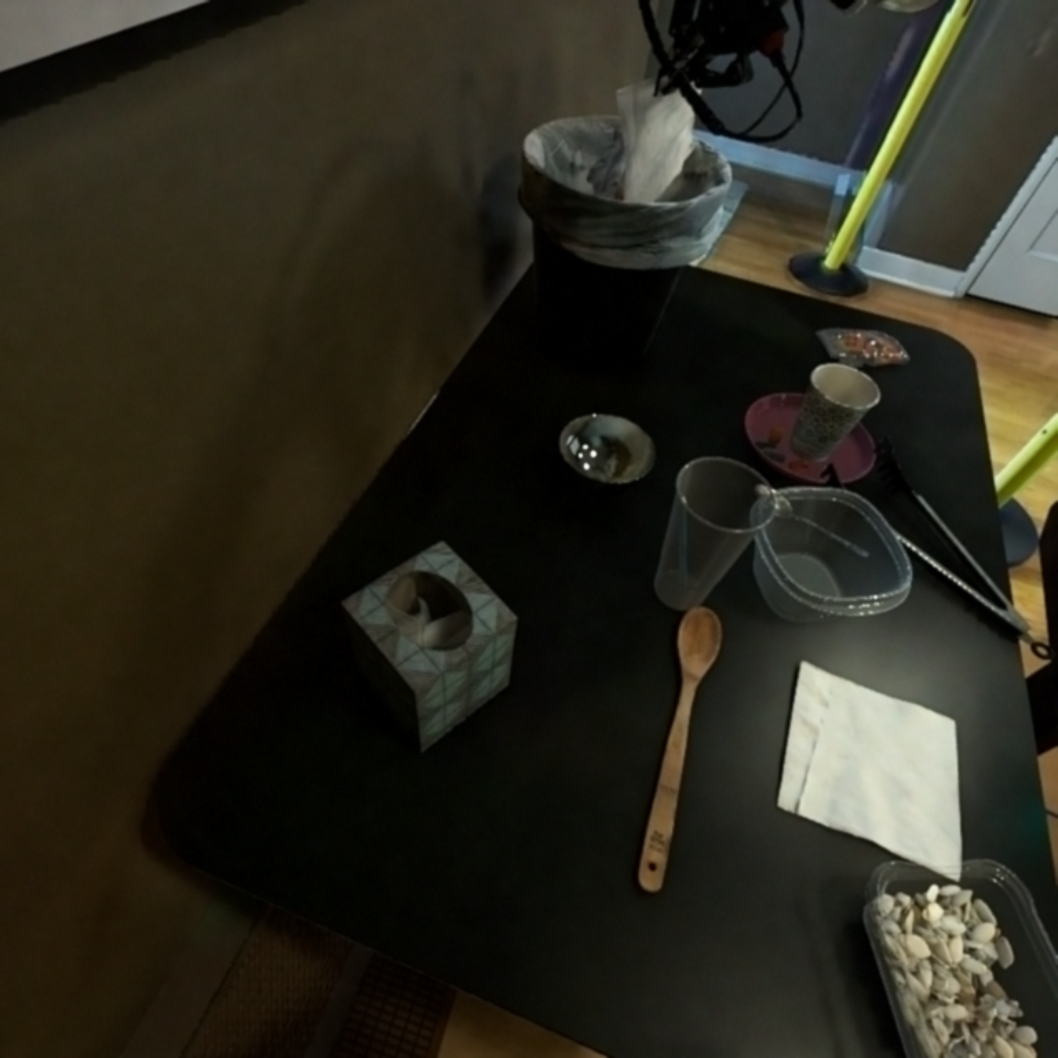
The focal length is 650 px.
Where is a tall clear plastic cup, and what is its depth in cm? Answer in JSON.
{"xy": [686, 568], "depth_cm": 67.4}
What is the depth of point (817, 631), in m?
0.748
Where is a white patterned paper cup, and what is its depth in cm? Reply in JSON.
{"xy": [816, 431], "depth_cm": 87.7}
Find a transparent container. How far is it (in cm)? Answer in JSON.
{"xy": [835, 531], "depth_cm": 79.1}
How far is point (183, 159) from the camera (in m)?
0.413
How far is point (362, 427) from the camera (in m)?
0.779
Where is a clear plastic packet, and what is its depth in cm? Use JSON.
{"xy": [857, 347], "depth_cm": 109.0}
